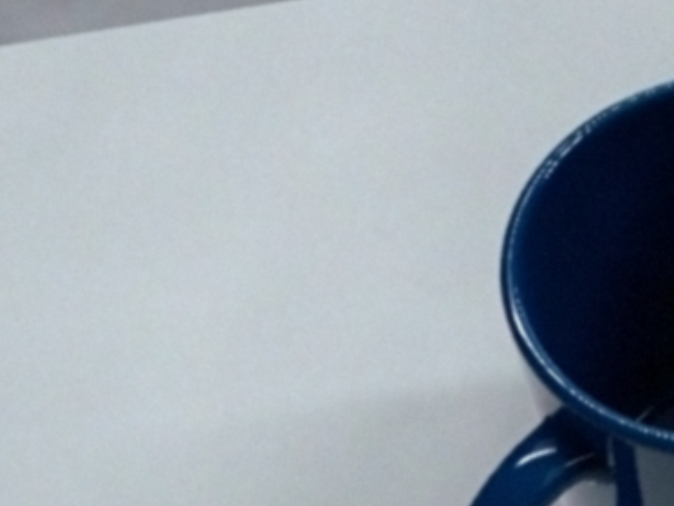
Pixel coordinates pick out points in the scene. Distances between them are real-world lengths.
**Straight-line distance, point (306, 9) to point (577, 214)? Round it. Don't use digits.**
Nineteen centimetres.

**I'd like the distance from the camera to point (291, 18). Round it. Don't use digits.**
Forty-nine centimetres.

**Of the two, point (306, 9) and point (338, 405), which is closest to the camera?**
Point (338, 405).

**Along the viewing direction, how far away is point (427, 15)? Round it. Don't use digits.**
Forty-eight centimetres.

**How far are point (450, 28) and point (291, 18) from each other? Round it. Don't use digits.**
Five centimetres.

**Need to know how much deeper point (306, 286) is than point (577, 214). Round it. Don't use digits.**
Eleven centimetres.

